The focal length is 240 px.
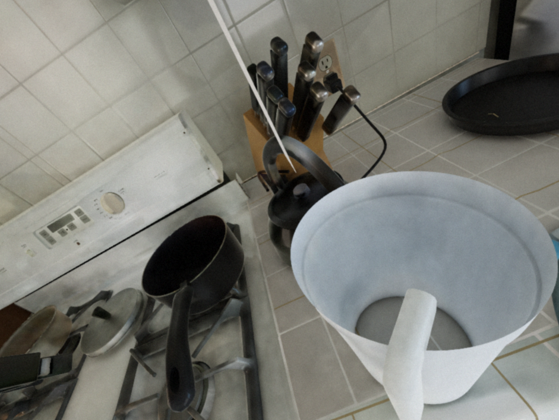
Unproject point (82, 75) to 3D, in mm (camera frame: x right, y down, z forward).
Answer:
(-416, -282, 495)

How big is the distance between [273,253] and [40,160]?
0.617 meters

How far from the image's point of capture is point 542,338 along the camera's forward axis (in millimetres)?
243

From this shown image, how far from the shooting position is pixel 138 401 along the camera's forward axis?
0.355 m

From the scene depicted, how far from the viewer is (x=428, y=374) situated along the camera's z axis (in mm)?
150

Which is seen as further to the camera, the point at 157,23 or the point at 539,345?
the point at 157,23

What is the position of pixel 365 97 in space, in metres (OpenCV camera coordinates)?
(0.235, -0.307, 0.667)

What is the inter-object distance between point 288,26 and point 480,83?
455 mm

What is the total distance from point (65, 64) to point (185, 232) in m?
0.418

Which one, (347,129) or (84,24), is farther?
(347,129)

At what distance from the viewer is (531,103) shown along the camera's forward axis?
0.466 meters

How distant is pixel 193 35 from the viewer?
1.652 ft

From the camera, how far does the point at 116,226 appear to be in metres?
0.569

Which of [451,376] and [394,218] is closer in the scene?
[451,376]

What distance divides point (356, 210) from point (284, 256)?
20.2cm

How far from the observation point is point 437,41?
0.629 meters

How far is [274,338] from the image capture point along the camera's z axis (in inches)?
14.19
